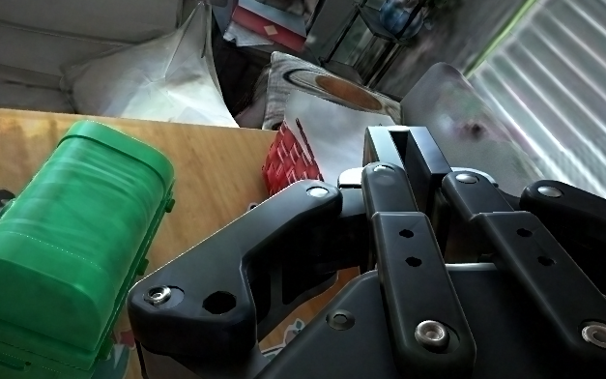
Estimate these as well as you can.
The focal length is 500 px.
Let me check the distance from the green box container seen at x=72, y=278 to the stuffed animal seen at x=276, y=1.
162 centimeters
Which one is less deep in the scene, the stuffed animal seen at x=276, y=1 or the green box container seen at x=72, y=278?
the green box container
Compute the depth of the potted plant seen at x=395, y=17 in camera coordinates.
188 centimeters
Is pixel x=296, y=149 nearer than 70 centimeters to the camera or not? Yes or no?
yes
Compare pixel x=43, y=172 with pixel x=230, y=54: which one is closer to the camera?
pixel x=43, y=172
i need the depth for pixel x=269, y=82
141 centimeters
In this picture, how far from the camera is pixel x=69, y=364?
23 centimeters
